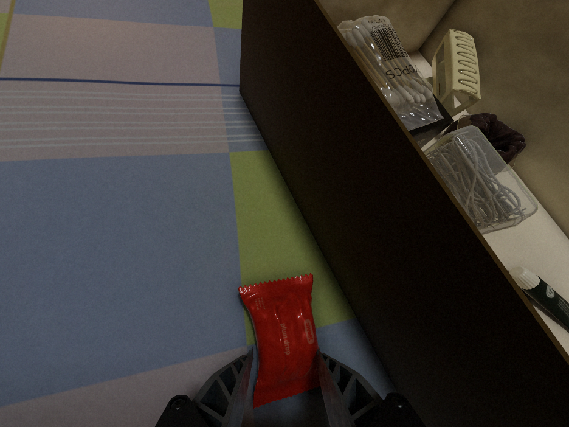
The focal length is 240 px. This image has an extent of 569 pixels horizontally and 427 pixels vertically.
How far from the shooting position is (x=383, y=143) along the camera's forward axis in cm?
9.4

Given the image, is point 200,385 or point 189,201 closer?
point 200,385

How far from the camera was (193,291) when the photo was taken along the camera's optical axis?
0.16 m

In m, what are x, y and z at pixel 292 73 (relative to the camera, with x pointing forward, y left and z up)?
(0.135, -0.004, 0.079)

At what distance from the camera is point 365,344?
173mm

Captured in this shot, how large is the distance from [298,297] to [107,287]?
0.410ft

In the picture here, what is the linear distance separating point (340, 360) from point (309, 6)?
203mm

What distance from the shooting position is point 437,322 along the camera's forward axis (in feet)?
0.34

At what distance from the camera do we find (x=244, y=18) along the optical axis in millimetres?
167

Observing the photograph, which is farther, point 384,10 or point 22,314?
point 384,10

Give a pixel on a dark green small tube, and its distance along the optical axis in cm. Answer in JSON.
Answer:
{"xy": [553, 298], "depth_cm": 20.0}

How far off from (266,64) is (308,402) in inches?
8.79

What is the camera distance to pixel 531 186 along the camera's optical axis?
255 mm

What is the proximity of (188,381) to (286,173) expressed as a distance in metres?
0.16

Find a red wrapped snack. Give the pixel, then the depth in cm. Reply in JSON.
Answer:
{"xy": [277, 339], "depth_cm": 14.1}

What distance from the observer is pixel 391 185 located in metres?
0.10

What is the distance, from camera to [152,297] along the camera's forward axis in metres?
0.15

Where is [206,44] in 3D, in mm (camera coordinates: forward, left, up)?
(239, 79, 170)

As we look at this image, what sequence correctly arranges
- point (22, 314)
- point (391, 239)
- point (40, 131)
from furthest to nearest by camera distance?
point (40, 131)
point (22, 314)
point (391, 239)
